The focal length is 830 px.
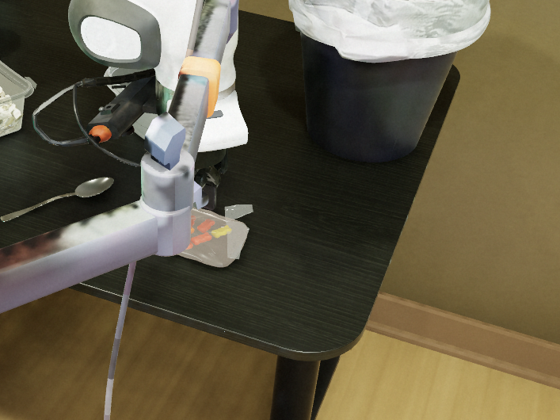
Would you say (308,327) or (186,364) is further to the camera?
(186,364)

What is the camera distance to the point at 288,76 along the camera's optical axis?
142.5 centimetres

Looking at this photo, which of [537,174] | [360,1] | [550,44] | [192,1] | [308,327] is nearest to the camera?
[192,1]

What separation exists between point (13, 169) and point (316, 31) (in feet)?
1.496

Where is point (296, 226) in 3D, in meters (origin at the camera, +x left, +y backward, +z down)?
(-0.022, -1.104, 0.022)

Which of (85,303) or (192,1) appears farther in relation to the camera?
(85,303)

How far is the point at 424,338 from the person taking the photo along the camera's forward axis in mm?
1910

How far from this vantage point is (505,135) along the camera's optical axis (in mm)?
1578

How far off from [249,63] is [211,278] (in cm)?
55.7

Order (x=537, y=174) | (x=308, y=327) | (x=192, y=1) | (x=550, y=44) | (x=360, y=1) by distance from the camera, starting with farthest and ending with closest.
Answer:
(x=537, y=174) → (x=550, y=44) → (x=360, y=1) → (x=308, y=327) → (x=192, y=1)

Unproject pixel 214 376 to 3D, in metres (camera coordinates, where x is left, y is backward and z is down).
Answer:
(0.143, -1.792, 0.361)

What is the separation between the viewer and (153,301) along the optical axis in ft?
3.181

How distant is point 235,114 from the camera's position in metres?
0.903

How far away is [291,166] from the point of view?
47.80 inches

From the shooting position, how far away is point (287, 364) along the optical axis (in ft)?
4.876

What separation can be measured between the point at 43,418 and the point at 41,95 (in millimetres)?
707

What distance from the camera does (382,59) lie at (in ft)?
3.504

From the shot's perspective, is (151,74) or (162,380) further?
(162,380)

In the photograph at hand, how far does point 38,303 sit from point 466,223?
0.985 m

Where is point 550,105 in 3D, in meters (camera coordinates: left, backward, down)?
(-0.486, -1.516, -0.189)

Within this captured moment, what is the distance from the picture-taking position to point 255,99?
4.447 ft

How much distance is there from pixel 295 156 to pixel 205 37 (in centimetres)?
65.2
